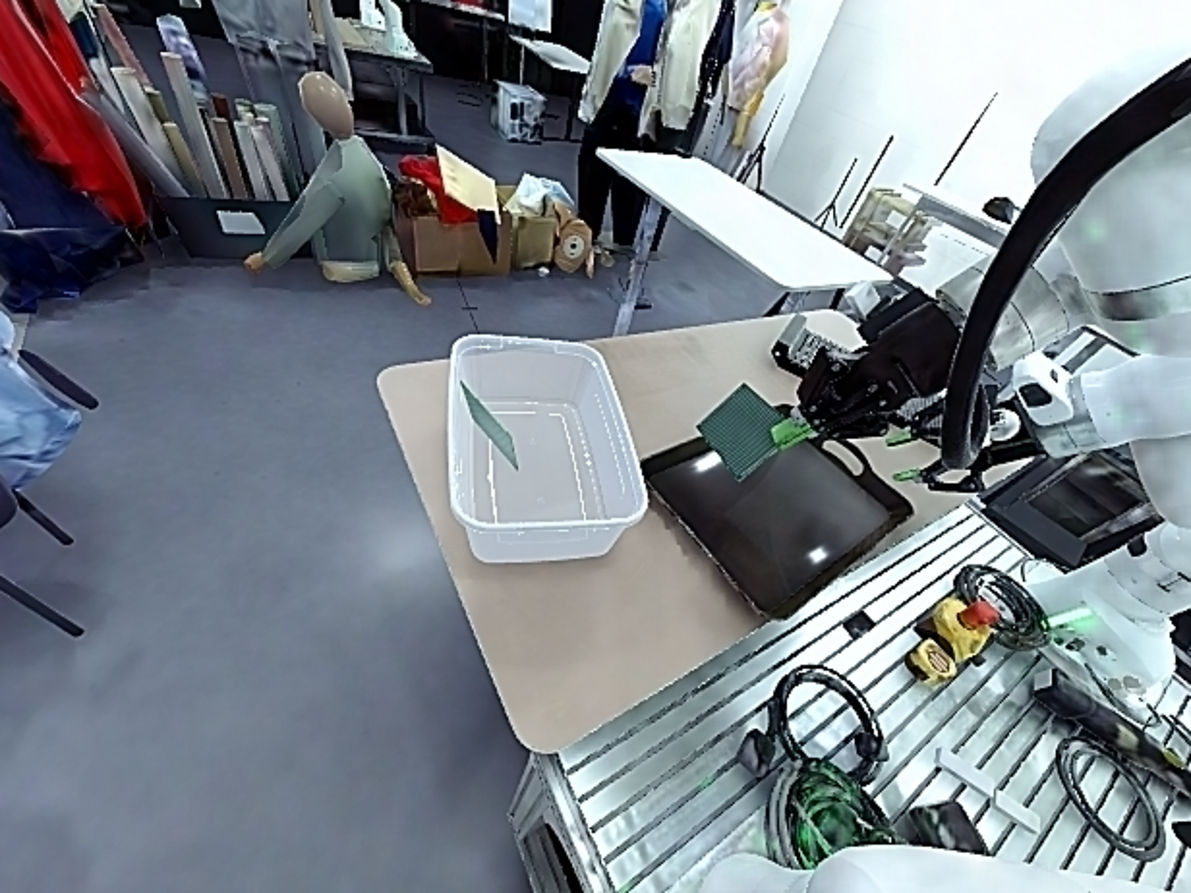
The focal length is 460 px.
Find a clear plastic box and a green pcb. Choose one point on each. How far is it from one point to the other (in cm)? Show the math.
Clear plastic box: at (584, 432), depth ≈ 71.3 cm
Green pcb: at (751, 420), depth ≈ 52.6 cm
Gap in the image plane ≈ 20.1 cm
Depth gap = 71.3 - 52.6 = 18.7 cm
Straight-line distance = √(gap in the image plane² + depth gap²) = √(20.1² + 18.7²) = 27.5 cm
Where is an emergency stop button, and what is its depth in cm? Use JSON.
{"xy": [944, 623], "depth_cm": 72.3}
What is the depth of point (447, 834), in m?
1.045
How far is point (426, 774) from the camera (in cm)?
110.9
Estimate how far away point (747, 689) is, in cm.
64.7
